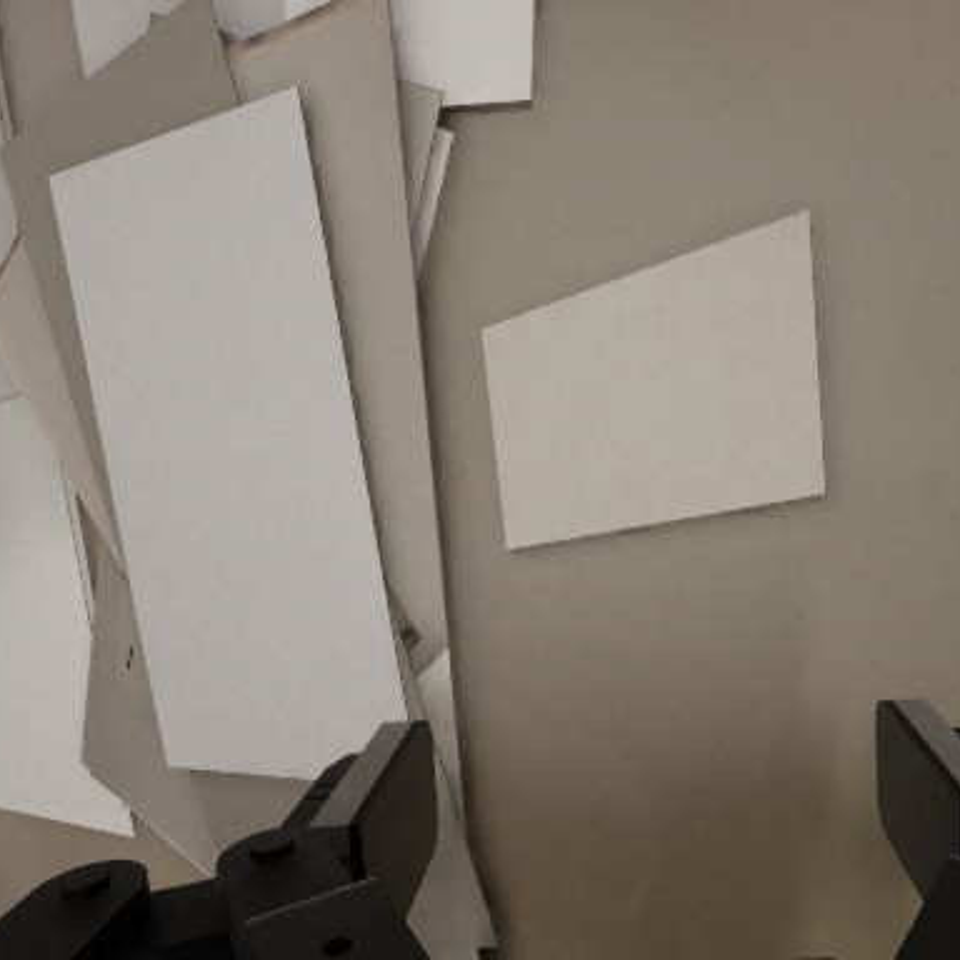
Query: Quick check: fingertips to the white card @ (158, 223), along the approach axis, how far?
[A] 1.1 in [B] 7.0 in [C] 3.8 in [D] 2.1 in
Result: B
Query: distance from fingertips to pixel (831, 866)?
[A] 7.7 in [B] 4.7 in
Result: B
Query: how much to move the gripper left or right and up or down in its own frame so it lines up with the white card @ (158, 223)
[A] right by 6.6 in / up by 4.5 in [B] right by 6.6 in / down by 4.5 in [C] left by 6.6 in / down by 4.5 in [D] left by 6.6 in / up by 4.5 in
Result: D
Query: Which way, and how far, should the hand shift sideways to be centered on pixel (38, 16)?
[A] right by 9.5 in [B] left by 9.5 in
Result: B
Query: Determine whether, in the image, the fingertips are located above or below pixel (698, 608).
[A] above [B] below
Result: B
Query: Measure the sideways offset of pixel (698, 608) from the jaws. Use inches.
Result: Right by 0.6 in.
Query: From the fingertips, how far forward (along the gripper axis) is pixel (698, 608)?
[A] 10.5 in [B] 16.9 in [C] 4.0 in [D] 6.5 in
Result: C
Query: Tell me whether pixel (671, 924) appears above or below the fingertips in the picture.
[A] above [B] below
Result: B
